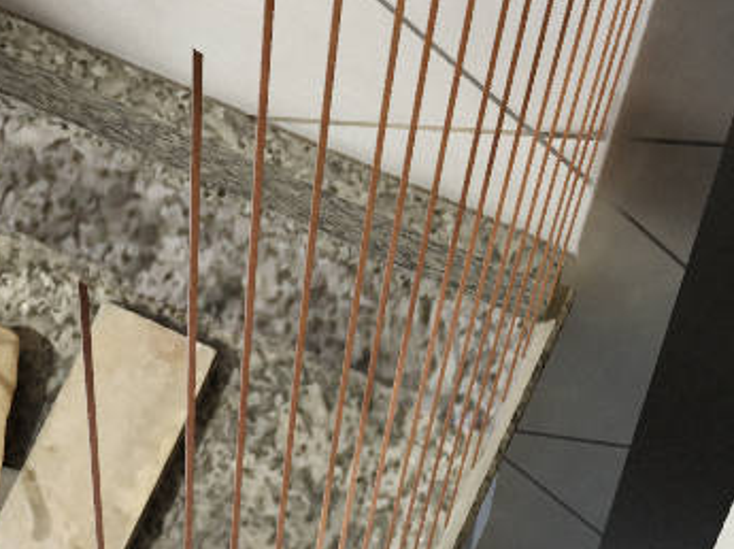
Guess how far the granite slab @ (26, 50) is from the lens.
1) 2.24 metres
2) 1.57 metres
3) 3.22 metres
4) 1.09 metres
1
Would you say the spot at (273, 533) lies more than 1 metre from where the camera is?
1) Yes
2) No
1
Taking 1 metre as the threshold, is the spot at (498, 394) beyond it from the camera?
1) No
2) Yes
2
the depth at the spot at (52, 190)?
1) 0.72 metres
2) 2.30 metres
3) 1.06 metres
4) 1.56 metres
2
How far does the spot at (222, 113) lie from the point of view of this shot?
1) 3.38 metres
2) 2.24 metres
2
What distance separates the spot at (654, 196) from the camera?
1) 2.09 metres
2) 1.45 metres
1
